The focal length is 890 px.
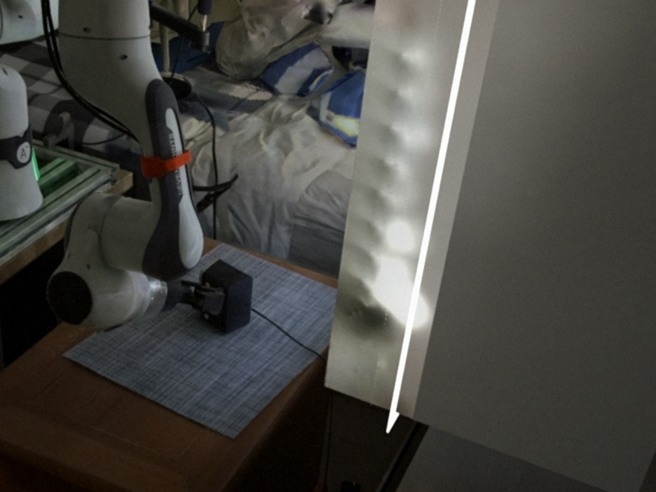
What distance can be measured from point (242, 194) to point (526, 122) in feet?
4.026

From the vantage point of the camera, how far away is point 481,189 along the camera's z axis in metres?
1.028

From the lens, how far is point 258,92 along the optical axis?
8.269 ft

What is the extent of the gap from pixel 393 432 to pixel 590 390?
3.982 ft

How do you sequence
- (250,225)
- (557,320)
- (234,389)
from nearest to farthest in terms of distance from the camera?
(557,320)
(234,389)
(250,225)

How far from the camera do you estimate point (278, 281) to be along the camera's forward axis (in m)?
1.676

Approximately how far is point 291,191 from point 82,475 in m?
1.005

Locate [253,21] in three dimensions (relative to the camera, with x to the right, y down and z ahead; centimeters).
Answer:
(-21.2, -63.3, 252.0)

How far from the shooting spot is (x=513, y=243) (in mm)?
1042

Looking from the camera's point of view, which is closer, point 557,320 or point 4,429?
point 557,320

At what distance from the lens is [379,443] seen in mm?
2215

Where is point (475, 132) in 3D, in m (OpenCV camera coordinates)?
(0.166, -0.128, 1.001)

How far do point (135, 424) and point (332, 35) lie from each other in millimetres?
1404

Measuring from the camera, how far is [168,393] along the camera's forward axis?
4.510 ft

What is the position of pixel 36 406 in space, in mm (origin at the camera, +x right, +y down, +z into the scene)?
(-434, 239, 1321)

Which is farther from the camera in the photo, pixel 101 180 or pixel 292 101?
pixel 292 101

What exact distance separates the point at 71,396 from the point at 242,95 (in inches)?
52.05

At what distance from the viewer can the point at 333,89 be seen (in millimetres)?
2590

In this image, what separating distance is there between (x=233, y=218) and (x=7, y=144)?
789 millimetres

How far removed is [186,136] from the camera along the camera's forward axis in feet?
7.259

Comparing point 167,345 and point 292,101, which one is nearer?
point 167,345

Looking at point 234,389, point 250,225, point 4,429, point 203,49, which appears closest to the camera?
point 4,429

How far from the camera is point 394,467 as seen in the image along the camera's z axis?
2099 mm
